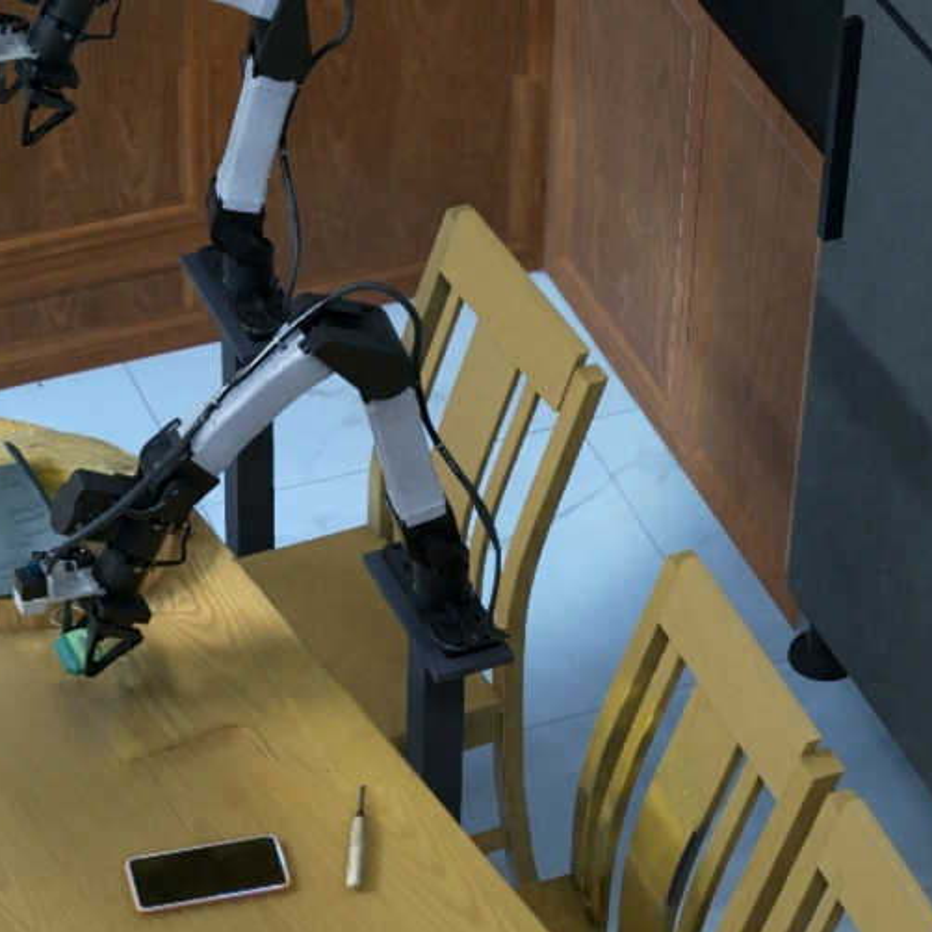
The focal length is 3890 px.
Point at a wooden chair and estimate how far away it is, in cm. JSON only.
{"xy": [459, 251], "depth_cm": 475.4}
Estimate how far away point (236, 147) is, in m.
4.671
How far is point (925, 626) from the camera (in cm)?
505.4
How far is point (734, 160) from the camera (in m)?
5.397
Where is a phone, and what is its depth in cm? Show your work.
Position in the image: (262, 869)
Endpoints: (130, 888), (285, 862)
Apparent size = sqrt((285 - 130)^2 + (888 - 862)^2) = 157 px
True size ≈ 16.5 cm
Depth = focal length * true size / apparent size = 3890 * 16.5 / 157 = 408.8 cm
